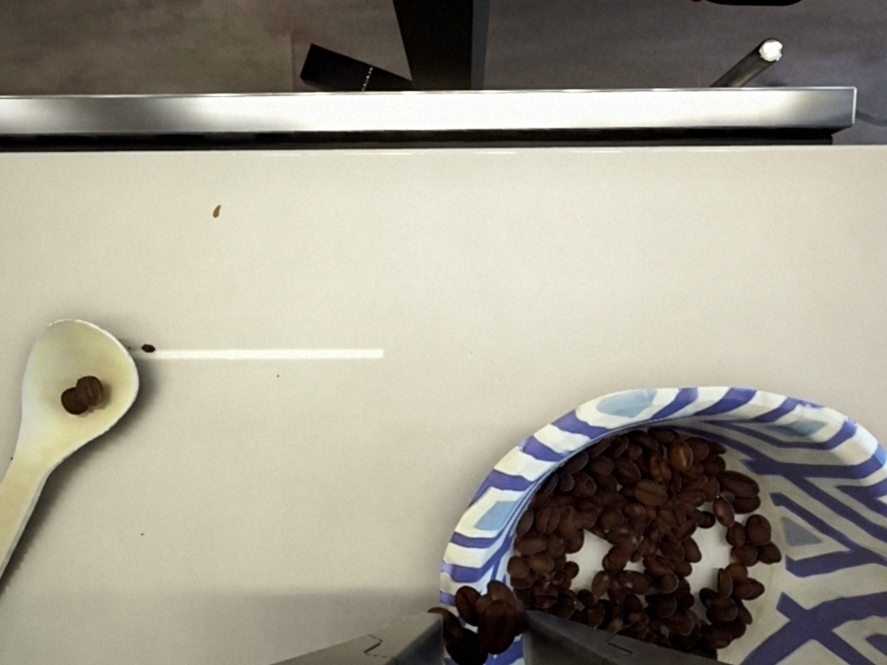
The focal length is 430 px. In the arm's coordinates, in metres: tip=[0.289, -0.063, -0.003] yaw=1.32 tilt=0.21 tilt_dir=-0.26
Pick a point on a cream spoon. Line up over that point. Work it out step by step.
Cream spoon: pixel (51, 441)
Going straight down, the gripper lands at: (481, 573)
Offset right in the image ≈ -0.151 m
Offset up in the image ≈ 0.033 m
Image right, in the arm's axes = (cos(yaw), sin(yaw)) = (cos(1.32), sin(1.32)) = (0.248, 0.969)
Image up, in the arm's axes = (-sin(yaw), cos(yaw)) = (-0.969, 0.248)
Move = offset right * image right + offset up * image up = -0.151 * (0.248, 0.969) + 0.033 * (-0.969, 0.248) = (-0.069, -0.138) m
New position = tip + move = (0.289, -0.063) + (-0.069, -0.138) = (0.220, -0.201) m
Length of the move = sqrt((-0.069)^2 + (-0.138)^2) = 0.154 m
Lined up to begin with (within 0.02 m)? 0.154 >= 0.02, so no
